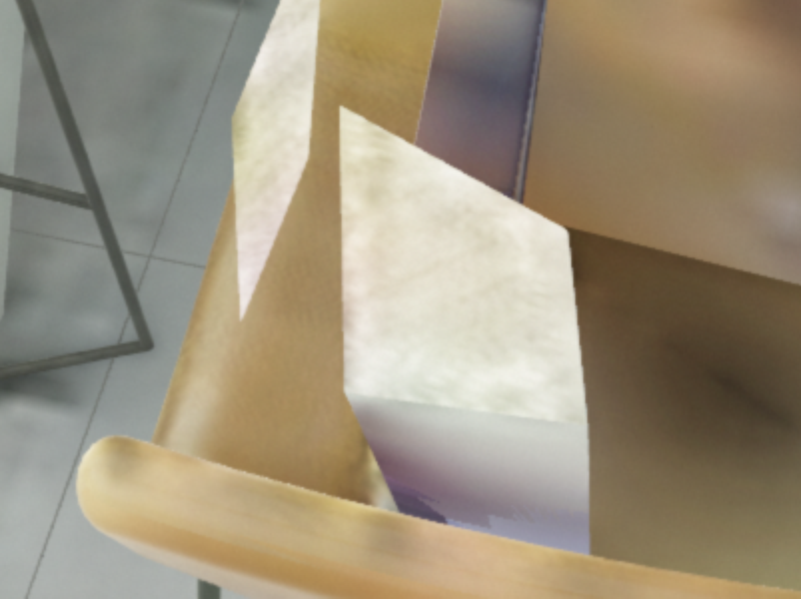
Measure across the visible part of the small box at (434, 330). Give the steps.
Actual size ≈ 8.8 cm
Opposite edges: (343, 332), (577, 328)
Size in the image = sqrt((577 - 343)^2 + (332 - 328)^2) = 234 px
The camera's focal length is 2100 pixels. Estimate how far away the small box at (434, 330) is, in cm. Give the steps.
Distance = focal length * actual size / size in the image = 2100 * 8.8 / 234 = 79.0 cm
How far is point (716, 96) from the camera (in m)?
0.993
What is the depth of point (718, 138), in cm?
101.7
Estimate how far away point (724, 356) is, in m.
1.080
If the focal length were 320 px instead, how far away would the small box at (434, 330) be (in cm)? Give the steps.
Distance = focal length * actual size / size in the image = 320 * 8.8 / 234 = 12.0 cm
